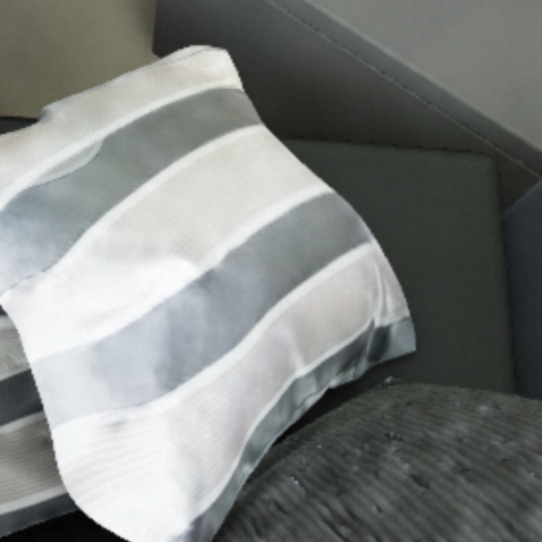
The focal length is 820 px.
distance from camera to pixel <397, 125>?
about 133.7 cm
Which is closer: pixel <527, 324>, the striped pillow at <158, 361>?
the striped pillow at <158, 361>
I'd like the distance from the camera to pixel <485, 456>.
about 67.8 cm
